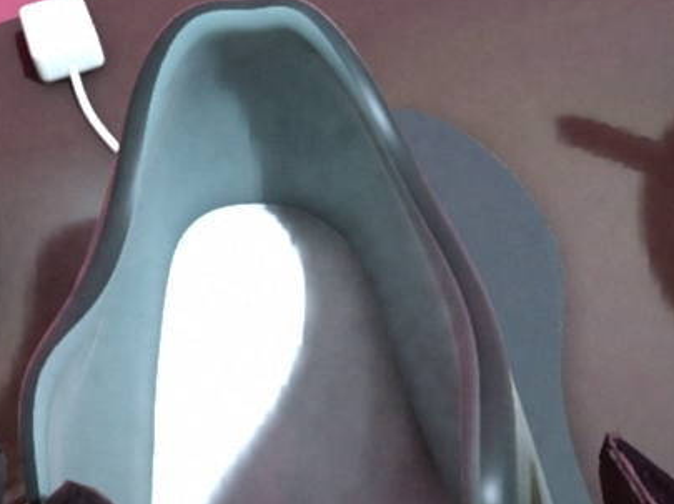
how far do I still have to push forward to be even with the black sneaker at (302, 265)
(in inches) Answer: around 4.3 inches
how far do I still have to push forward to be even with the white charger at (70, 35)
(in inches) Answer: around 10.7 inches
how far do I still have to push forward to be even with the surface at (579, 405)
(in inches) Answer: around 3.9 inches
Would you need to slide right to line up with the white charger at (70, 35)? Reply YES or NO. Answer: NO
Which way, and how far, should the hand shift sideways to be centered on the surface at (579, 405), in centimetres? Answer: 8.6 centimetres right
